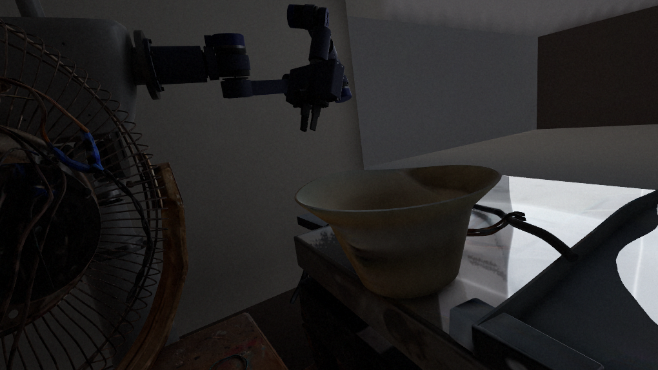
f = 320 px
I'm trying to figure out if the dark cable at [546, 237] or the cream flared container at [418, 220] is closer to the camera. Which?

the cream flared container

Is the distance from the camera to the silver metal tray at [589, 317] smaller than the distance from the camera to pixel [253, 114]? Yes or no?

yes

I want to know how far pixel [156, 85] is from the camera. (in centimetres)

87.8 centimetres

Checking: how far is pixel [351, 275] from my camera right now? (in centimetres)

27.4 centimetres

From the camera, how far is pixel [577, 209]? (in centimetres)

34.4 centimetres

